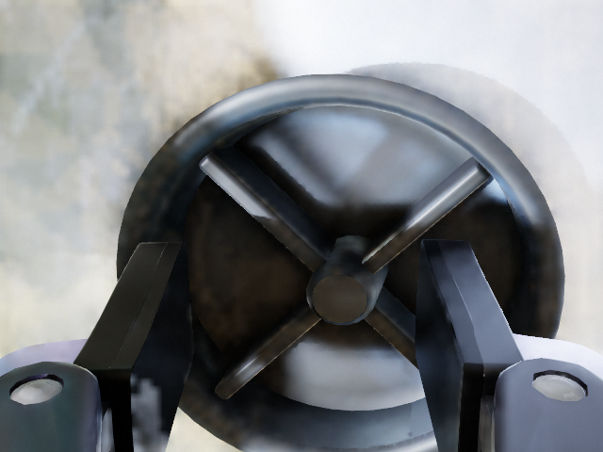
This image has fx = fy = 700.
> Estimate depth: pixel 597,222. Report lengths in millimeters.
around 148 millimetres
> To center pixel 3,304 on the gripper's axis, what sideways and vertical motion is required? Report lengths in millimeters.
66 millimetres left, then 20 millimetres down
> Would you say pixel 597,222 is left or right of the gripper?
right
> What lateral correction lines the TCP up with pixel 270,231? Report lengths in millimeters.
6 millimetres left
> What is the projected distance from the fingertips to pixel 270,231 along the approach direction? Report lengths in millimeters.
around 13 millimetres
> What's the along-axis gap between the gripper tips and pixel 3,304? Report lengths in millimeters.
around 33 millimetres
